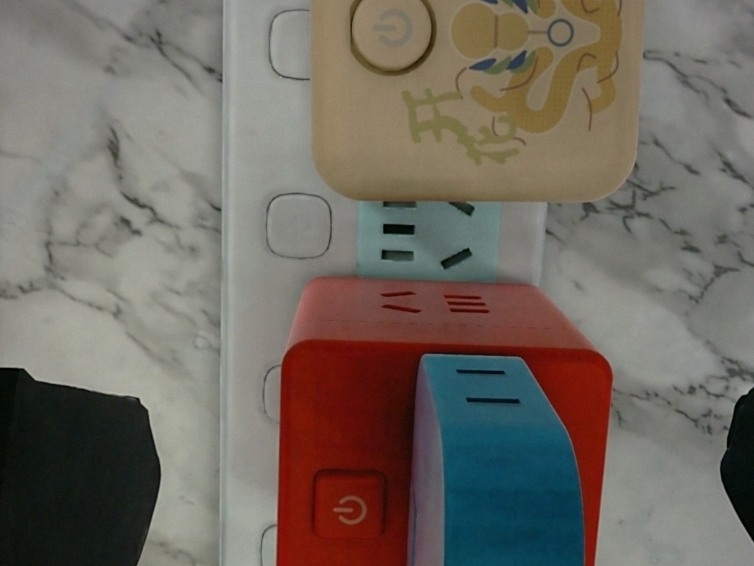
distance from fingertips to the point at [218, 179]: 14.0 centimetres
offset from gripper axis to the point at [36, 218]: 10.3 centimetres left and 3.9 centimetres down
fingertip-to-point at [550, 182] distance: 5.2 centimetres
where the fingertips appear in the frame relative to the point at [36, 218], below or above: below
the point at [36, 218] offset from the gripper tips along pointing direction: 12.1 centimetres
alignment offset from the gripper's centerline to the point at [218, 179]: 5.4 centimetres left and 3.0 centimetres down
